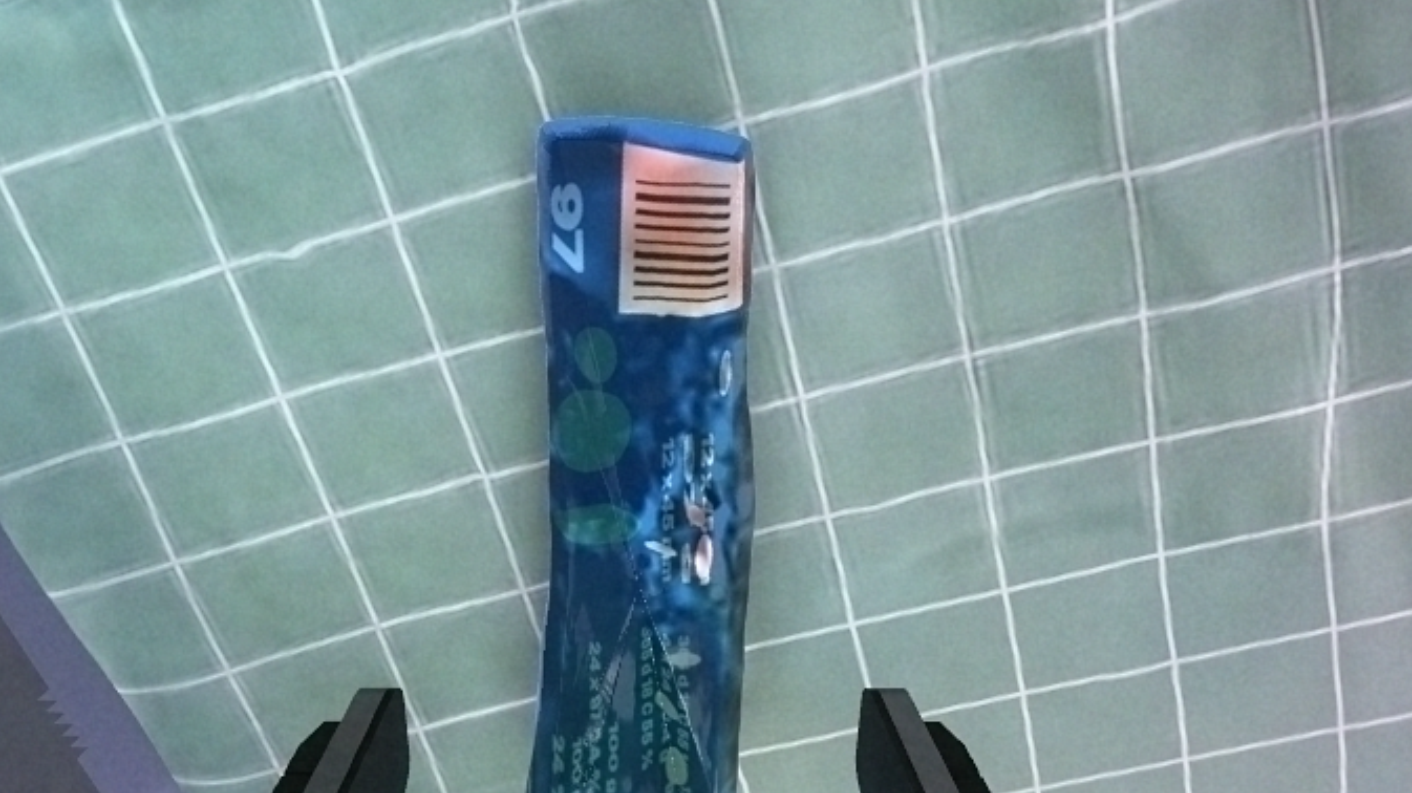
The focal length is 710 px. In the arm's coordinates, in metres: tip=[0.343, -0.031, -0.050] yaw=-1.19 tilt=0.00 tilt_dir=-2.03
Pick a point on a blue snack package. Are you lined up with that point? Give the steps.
Blue snack package: pixel (634, 445)
Going straight down, the gripper lands at: (633, 595)
Gap right in the image ≈ 0.001 m
Gap up in the image ≈ 0.036 m
Image right, in the arm's axes = (cos(yaw), sin(yaw)) = (cos(-1.19), sin(-1.19)) = (0.372, -0.928)
Image up, in the arm's axes = (-sin(yaw), cos(yaw)) = (0.928, 0.372)
Move = gap right × image right + gap up × image up = 0.001 × (0.372, -0.928) + 0.036 × (0.928, 0.372) = (0.034, 0.012) m
Target = tip + move = (0.343, -0.031) + (0.034, 0.012) = (0.377, -0.019) m
Distance to move = √(0.034² + 0.012²) = 0.036 m
Lined up (within 0.02 m)? 0.036 ≥ 0.02, so no
